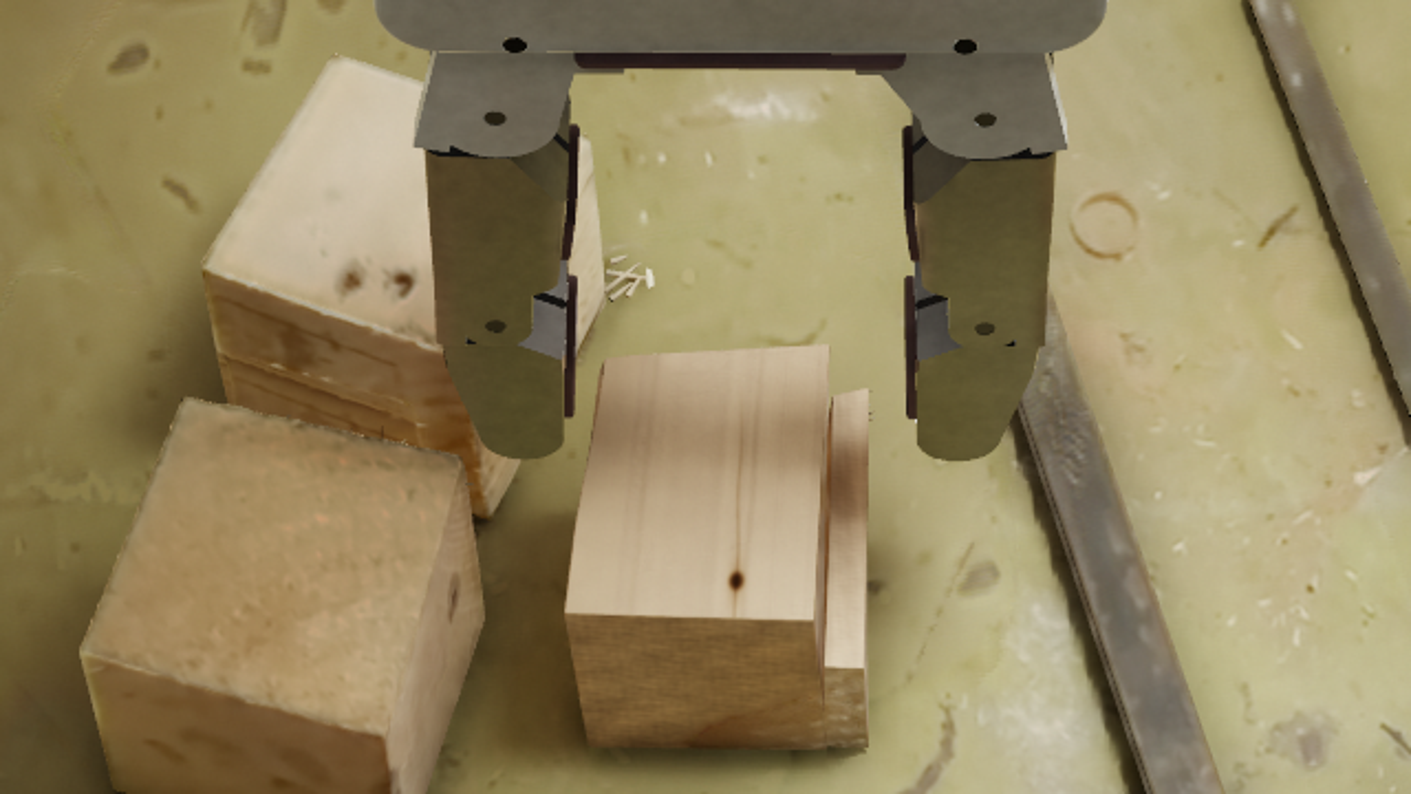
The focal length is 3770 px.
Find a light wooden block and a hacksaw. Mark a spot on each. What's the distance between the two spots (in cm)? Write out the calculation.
Light wooden block: pixel (741, 481), depth ≈ 95.2 cm
Hacksaw: pixel (1116, 627), depth ≈ 99.5 cm
Offset across the image ≈ 10.7 cm
Depth offset = 99.5 − 95.2 = 4.3 cm
Total distance = √(offset across the image² + depth offset²) = √(10.7² + 4.3²) = 11.5 cm
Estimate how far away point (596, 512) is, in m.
0.95
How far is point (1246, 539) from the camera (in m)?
1.03
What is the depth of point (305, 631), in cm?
92.6
